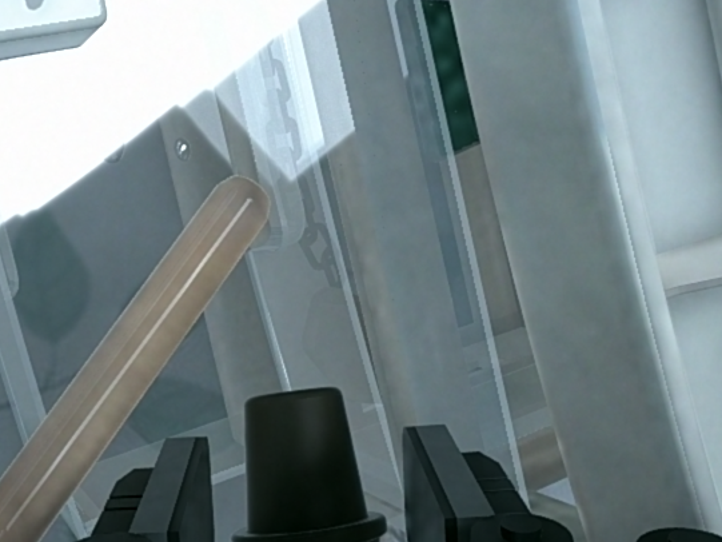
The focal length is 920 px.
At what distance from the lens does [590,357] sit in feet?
0.477

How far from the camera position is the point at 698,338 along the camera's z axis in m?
0.168

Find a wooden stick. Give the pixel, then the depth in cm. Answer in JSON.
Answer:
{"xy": [240, 215], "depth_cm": 18.2}

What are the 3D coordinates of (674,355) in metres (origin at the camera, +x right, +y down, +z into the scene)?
(0.044, 0.012, 0.134)

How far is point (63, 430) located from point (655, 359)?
0.103 m

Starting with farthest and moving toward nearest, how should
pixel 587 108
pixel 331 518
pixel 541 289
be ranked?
pixel 331 518 → pixel 541 289 → pixel 587 108

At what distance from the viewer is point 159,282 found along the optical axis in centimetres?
17.8

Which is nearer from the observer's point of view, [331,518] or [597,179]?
[597,179]

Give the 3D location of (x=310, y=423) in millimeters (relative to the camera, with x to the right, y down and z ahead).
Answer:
(-10, 29, 181)

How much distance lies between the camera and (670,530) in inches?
4.56

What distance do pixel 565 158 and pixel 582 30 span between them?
19mm

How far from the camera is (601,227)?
13.4cm

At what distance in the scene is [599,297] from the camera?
13.9 centimetres

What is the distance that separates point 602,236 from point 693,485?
1.46 inches

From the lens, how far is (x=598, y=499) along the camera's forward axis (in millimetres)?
157

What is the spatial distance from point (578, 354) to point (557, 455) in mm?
99

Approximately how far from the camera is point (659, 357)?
0.437 feet

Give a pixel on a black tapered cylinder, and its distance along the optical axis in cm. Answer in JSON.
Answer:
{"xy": [319, 518], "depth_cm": 17.7}

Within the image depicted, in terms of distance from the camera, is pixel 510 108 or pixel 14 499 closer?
pixel 510 108
